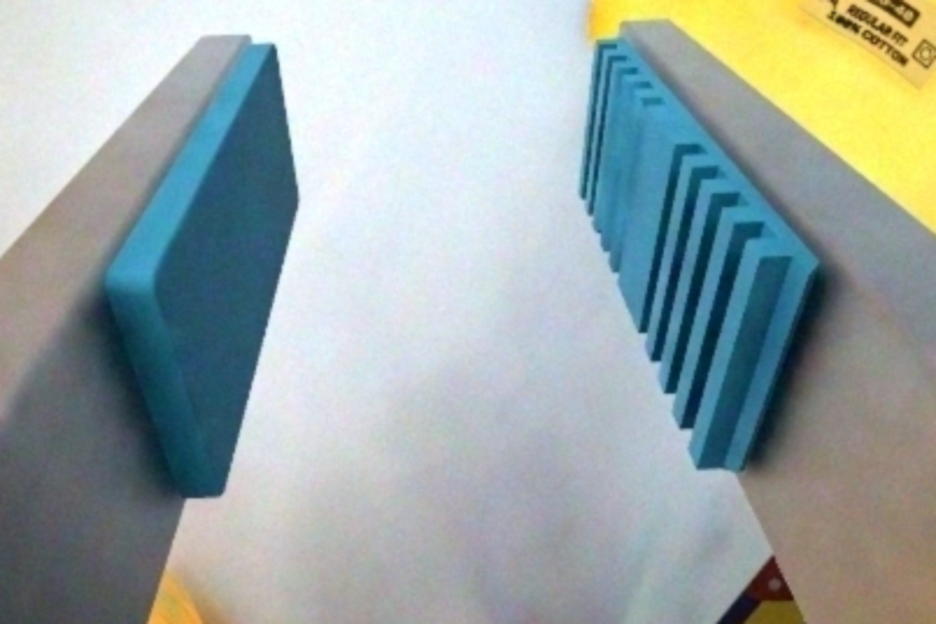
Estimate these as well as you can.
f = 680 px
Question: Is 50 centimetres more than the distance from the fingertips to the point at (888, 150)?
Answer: yep

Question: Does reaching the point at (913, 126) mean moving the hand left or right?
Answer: right

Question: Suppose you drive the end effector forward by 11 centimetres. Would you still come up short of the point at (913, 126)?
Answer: yep

